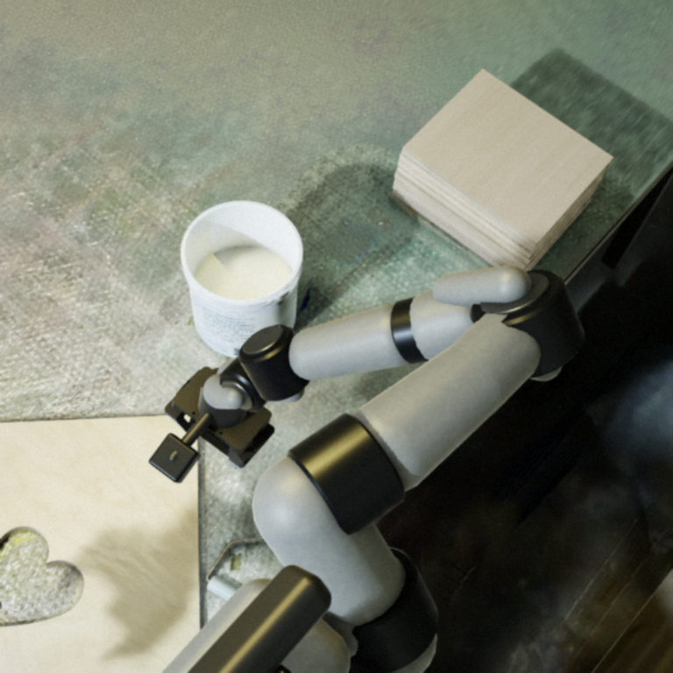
Quick one: depth of point <126, 90>?
(A) 2.56m
(B) 1.22m
(C) 0.84m
(D) 1.76m
D

More than 0.8m between the camera and the white bucket near <257, 294>?
(A) No
(B) Yes
B

Find the depth of the paint roller near <215, 586>.
(A) 1.40m
(B) 5.92m
(C) 2.88m
(D) 0.68m
A

distance from camera to the plywood blank near <486, 170>?
(A) 1.58m
(B) 2.73m
A

Distance of point <468, 42> from the lens?
(A) 4.46m
(B) 1.85m
(C) 2.88m
B

